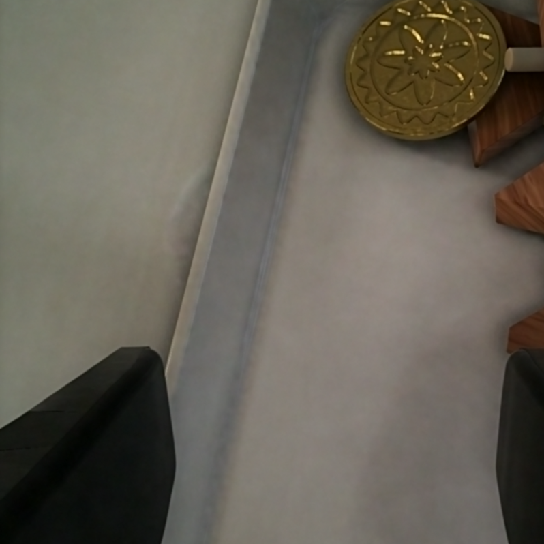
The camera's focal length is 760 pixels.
the gold coin at 429,78 width (m):
0.039
measured depth of the gold coin at 429,78 (m):
0.182
